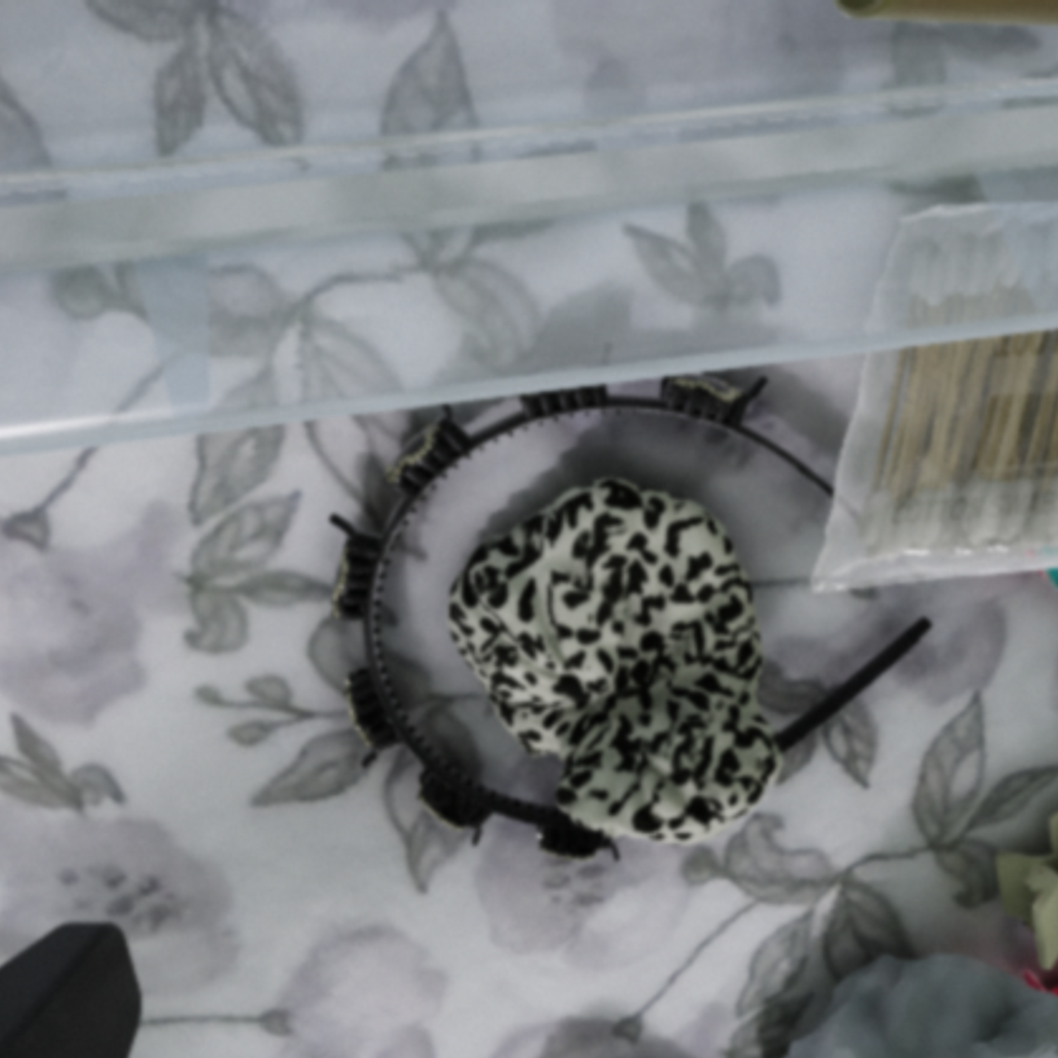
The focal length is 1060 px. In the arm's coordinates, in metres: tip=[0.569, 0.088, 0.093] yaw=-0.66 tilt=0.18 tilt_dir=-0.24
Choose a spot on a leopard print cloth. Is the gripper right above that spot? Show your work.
Leopard print cloth: pixel (549, 609)
Spot straight below the gripper: (513, 452)
Error right in the picture ≈ 0.005 m
Error up in the picture ≈ -0.029 m
Picture right, in the arm's axes = (cos(yaw), sin(yaw)) = (cos(-0.66), sin(-0.66)) = (0.790, -0.613)
Picture up, in the arm's axes = (-sin(yaw), cos(yaw)) = (0.613, 0.790)
Move = error right × picture right + error up × picture up = 0.005 × (0.790, -0.613) + (-0.029) × (0.613, 0.790) = (-0.014, -0.026) m
New position = tip + move = (0.569, 0.088) + (-0.014, -0.026) = (0.555, 0.062) m
Distance to move = √((-0.014)² + (-0.026)²) = 0.030 m
Lined up (within 0.02 m)? 0.030 ≥ 0.02, so no
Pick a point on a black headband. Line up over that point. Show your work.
Black headband: pixel (438, 776)
Spot straight below the gripper: (513, 452)
Error right in the picture ≈ -0.023 m
Error up in the picture ≈ -0.077 m
Picture right, in the arm's axes = (cos(yaw), sin(yaw)) = (cos(-0.66), sin(-0.66)) = (0.790, -0.613)
Picture up, in the arm's axes = (-sin(yaw), cos(yaw)) = (0.613, 0.790)
Move = error right × picture right + error up × picture up = -0.023 × (0.790, -0.613) + (-0.077) × (0.613, 0.790) = (-0.065, -0.047) m
New position = tip + move = (0.569, 0.088) + (-0.065, -0.047) = (0.504, 0.041) m
Distance to move = √((-0.065)² + (-0.047)²) = 0.080 m
Already lined up (within 0.02 m)? 0.080 ≥ 0.02, so no
